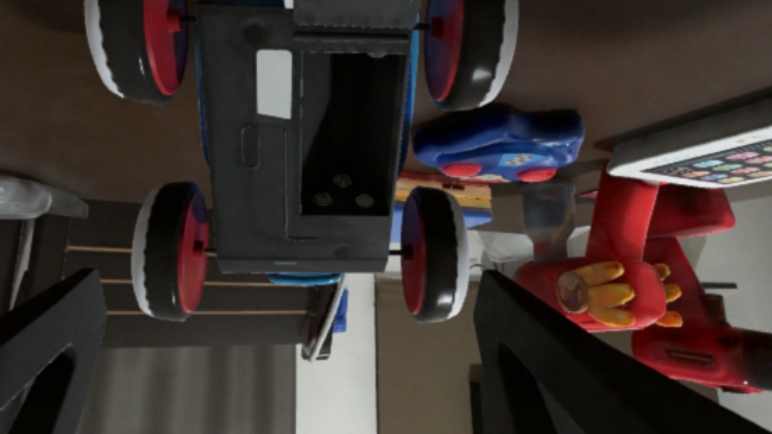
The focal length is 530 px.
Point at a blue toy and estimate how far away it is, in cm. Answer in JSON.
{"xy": [485, 155], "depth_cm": 33.0}
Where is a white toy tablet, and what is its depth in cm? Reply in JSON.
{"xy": [735, 137], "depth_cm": 30.9}
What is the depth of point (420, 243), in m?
0.18
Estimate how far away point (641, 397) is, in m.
0.07
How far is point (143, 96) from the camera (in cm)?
14.5
